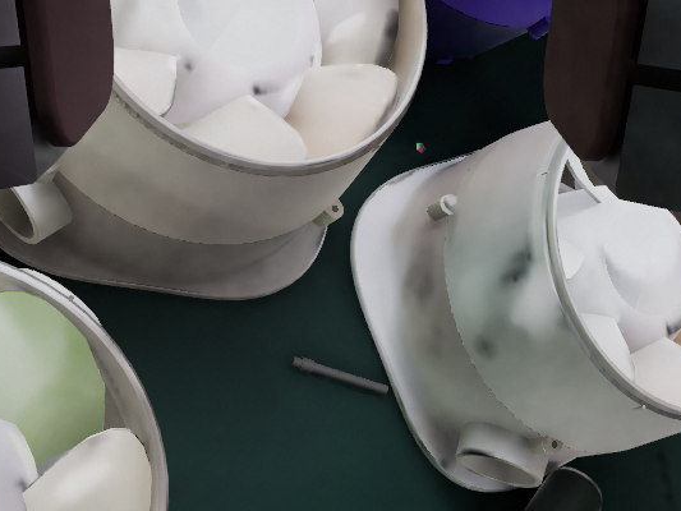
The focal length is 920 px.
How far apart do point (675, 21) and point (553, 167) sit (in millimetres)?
195

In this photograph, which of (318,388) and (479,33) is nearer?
(318,388)

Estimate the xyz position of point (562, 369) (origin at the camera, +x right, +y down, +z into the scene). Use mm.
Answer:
(72, 37, 296)

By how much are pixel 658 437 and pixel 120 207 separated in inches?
7.86

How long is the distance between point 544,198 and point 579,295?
0.142 ft

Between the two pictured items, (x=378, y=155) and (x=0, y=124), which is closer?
(x=0, y=124)

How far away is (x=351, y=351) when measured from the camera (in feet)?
1.174

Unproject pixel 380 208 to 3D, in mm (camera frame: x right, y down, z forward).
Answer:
(16, -19, 374)

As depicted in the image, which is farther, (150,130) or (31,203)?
(31,203)

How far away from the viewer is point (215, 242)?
28.7 cm

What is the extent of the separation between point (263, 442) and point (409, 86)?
0.140 metres

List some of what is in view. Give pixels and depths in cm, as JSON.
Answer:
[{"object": "dark grey rod", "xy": [304, 366], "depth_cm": 34.3}]

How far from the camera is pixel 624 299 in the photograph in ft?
1.040

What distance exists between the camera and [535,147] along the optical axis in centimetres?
31.4

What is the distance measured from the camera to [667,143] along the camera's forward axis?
0.113 metres

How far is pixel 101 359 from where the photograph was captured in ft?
0.786

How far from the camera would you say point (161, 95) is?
0.252m

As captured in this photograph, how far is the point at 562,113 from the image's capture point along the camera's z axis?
0.133 metres
